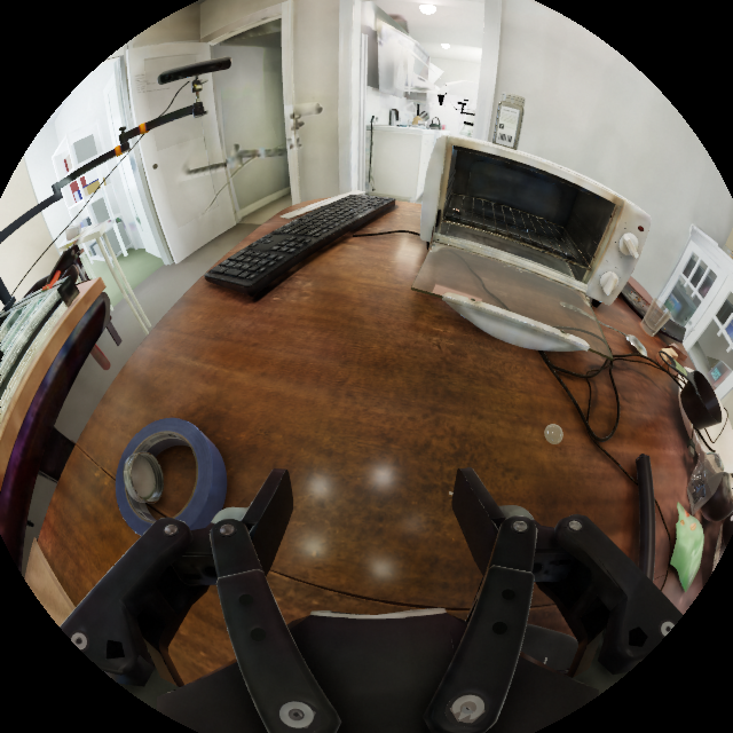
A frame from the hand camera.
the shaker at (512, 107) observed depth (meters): 0.255
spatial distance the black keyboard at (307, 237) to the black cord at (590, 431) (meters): 0.485
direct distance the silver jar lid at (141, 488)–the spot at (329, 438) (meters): 0.176
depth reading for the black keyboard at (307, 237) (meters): 0.426
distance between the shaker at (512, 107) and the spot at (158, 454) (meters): 0.652
